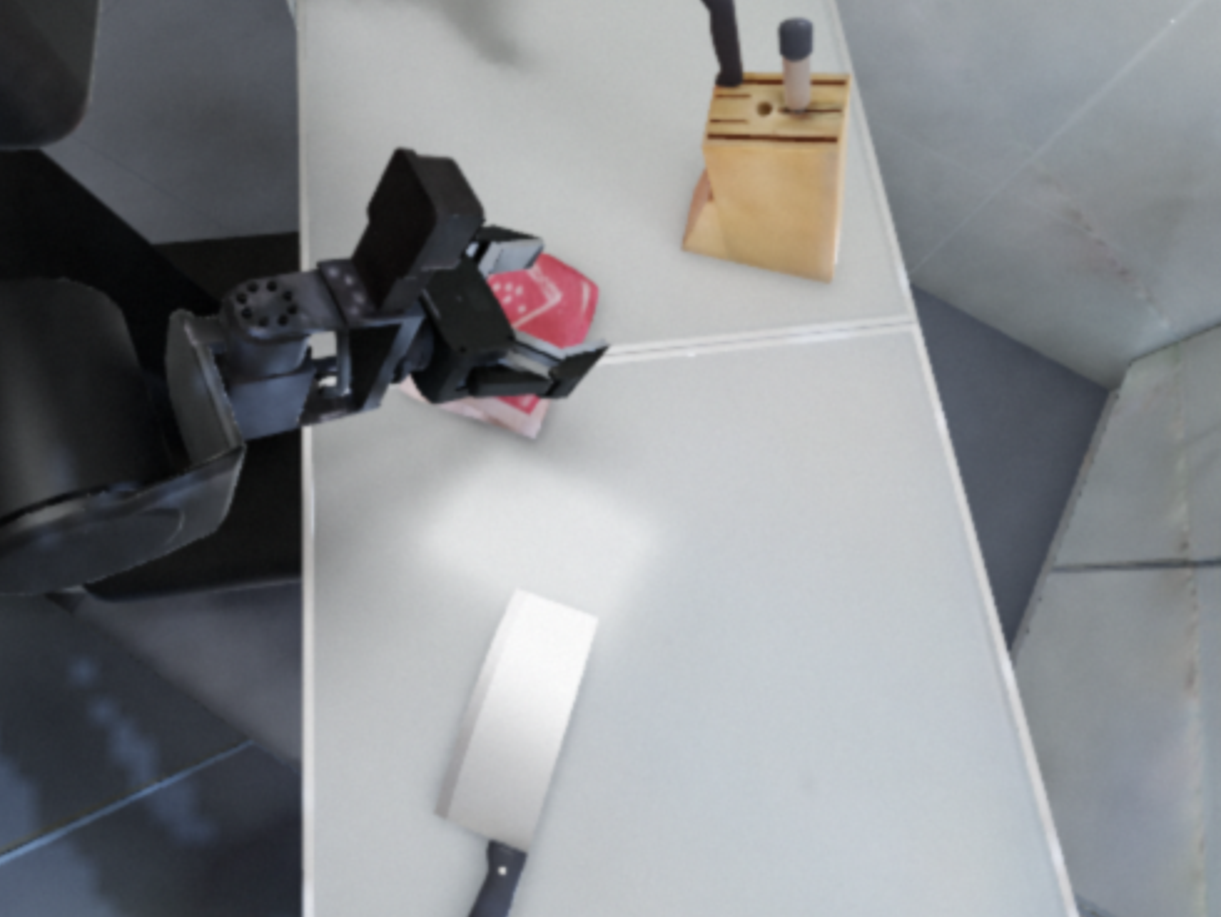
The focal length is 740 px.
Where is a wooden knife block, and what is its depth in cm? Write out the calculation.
Location: (751, 168)
Edge pixels: (702, 152), (844, 179)
Span in the image = √((844 - 702)² + (179 - 152)²) = 145 px
Physical span ≈ 11.3 cm
Distance from the camera = focal length · physical span / span in the image = 740 · 11.3 / 145 = 57.7 cm
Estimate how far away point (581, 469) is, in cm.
68.8
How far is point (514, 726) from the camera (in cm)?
61.1
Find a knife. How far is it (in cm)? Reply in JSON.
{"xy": [723, 53], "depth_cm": 55.8}
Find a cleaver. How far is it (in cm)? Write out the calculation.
Location: (497, 723)
Edge pixels: (449, 763), (545, 792)
Span in the image = √((545 - 449)² + (792 - 763)²) = 100 px
Physical span ≈ 8.1 cm
Distance from the camera = focal length · physical span / span in the image = 740 · 8.1 / 100 = 59.9 cm
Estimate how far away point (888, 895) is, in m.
0.597
